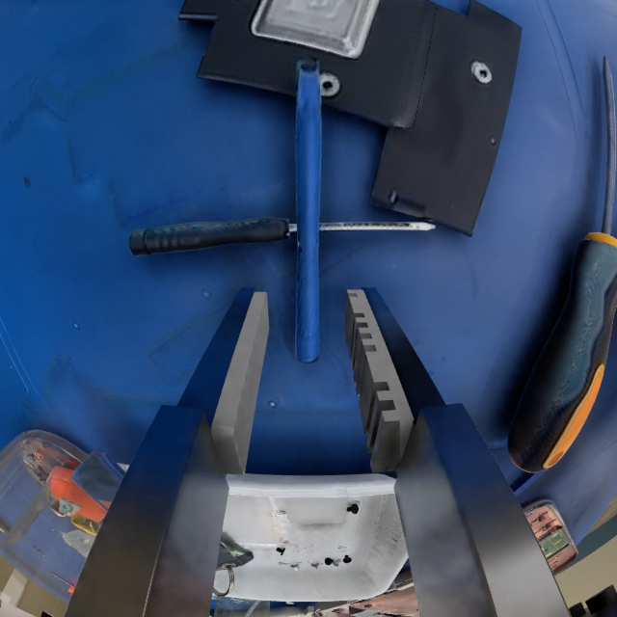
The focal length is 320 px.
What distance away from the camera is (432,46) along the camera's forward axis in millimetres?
59

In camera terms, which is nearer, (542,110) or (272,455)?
(542,110)

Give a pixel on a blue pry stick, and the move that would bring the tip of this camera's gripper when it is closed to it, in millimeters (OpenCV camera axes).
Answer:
[308, 174], offset (0, -29, -15)

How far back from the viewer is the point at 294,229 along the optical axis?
0.076 meters

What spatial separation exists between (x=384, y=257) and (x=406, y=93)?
1.75 inches

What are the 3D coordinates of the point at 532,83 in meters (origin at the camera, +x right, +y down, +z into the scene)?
(0.070, -0.070, 0.063)

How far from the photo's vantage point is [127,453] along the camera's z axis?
110mm

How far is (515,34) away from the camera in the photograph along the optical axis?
54 mm

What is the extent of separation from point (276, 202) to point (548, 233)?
86 mm

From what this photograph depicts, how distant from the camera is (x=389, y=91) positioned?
6.3 cm

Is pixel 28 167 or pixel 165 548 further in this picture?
pixel 28 167

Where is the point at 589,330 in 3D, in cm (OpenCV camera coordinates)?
(8.7, 0.7, 7.0)

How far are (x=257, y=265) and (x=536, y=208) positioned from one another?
0.286ft

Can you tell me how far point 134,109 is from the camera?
0.219ft

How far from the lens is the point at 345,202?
3.07 inches

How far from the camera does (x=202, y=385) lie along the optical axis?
0.145ft

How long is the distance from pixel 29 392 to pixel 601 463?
1.094ft

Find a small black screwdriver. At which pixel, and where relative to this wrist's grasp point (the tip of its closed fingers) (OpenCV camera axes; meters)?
(175, 241), offset (-0.033, -0.017, -0.005)
